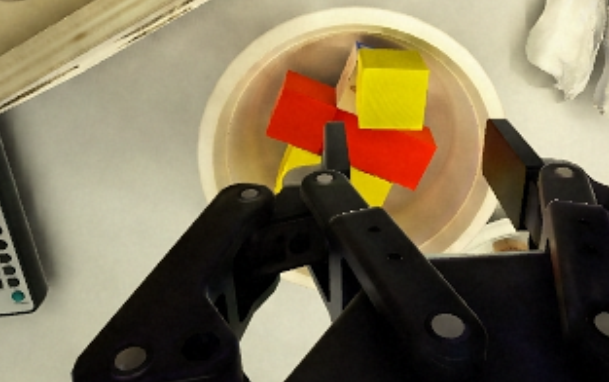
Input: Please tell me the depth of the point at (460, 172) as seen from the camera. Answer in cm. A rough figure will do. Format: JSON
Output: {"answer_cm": 28}
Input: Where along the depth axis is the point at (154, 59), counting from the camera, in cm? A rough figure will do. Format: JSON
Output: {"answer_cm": 29}
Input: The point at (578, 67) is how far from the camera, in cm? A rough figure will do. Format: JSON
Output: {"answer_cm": 25}
